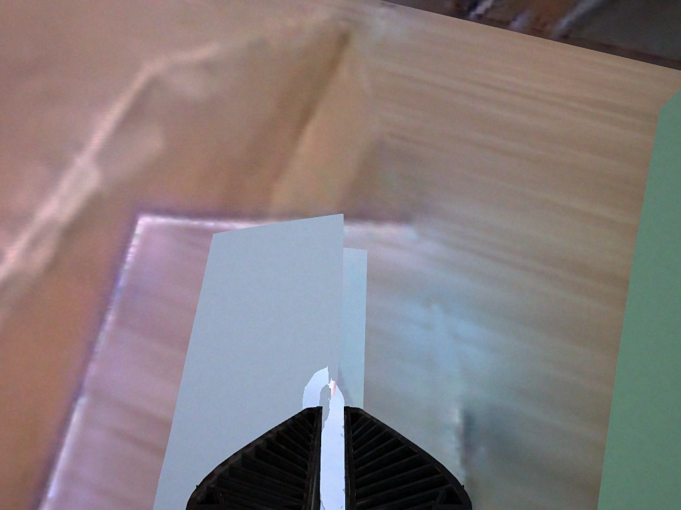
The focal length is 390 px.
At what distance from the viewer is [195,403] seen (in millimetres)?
143

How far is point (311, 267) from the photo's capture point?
14.7 cm

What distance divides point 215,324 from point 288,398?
43 mm

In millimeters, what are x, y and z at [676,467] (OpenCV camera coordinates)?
(95, 60, 111)

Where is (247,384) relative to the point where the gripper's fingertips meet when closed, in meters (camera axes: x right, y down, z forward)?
(-0.031, -0.011, 0.022)

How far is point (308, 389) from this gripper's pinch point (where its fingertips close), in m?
0.02

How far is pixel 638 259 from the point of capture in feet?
0.54

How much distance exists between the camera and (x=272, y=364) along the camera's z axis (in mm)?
138

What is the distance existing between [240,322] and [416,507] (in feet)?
0.31

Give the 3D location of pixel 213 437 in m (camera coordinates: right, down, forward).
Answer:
(-0.044, 0.064, 0.136)

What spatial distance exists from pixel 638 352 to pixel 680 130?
0.10m

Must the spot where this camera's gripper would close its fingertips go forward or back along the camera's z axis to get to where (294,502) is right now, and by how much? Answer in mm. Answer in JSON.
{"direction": "back", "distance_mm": 40}

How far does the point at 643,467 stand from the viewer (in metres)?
0.12

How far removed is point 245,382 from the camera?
0.14 meters

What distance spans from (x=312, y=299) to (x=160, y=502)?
0.09m

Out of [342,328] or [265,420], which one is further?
[342,328]

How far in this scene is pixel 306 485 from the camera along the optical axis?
0.08 m

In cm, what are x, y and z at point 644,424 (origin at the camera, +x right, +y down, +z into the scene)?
(10.0, 5.6, 12.8)

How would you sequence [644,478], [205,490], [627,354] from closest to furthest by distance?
1. [205,490]
2. [644,478]
3. [627,354]

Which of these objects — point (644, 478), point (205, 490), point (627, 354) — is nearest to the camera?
point (205, 490)

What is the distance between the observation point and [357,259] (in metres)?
0.17

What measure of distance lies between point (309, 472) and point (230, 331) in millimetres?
75

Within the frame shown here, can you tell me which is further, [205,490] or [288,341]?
[288,341]

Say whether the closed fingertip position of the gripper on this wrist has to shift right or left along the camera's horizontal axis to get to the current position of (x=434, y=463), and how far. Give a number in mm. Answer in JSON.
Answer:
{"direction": "right", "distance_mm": 24}

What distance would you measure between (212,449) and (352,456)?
0.07 metres

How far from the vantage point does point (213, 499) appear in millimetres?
81

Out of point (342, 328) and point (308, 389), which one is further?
point (342, 328)
